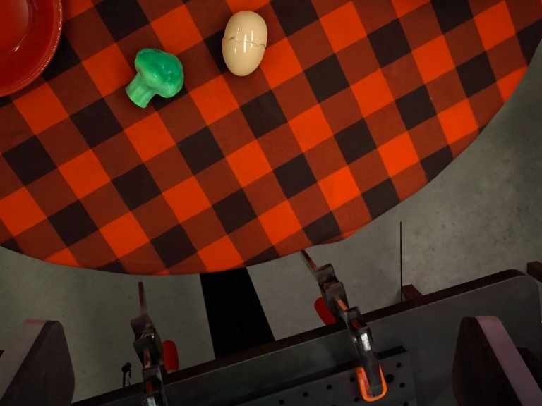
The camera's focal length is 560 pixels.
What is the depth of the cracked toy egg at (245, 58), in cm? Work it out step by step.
Actual size: about 3.9 cm
Opposite edges: (223, 54), (260, 61)
Size in the image = sqrt((260 - 223)^2 + (61 - 54)^2) = 38 px
Distance = focal length * actual size / size in the image = 560 * 3.9 / 38 = 57.5 cm
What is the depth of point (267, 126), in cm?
63.3
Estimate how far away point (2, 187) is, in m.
0.597
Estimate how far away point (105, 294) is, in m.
1.423
